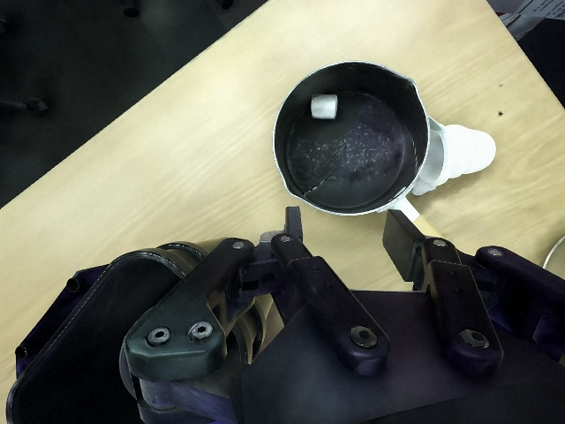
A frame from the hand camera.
Estimate how far from the lens the point at column 362, row 102 is. [cm]
39.0 cm
Tell me the distance from the camera to the point at column 320, row 362. [cm]
7.0 cm
depth from camera for the saucepan near column 309, row 157
[cm]
40.2 cm
How much farther than the point at column 325, row 366 is the point at column 431, row 301 from the camera (cm)?
2.3 cm
How far away does the small white cylinder near column 328, row 111 sit from the point where this was shot (cm)?
37.4 cm
depth from camera for the point at column 460, row 317
[cm]
7.5 cm
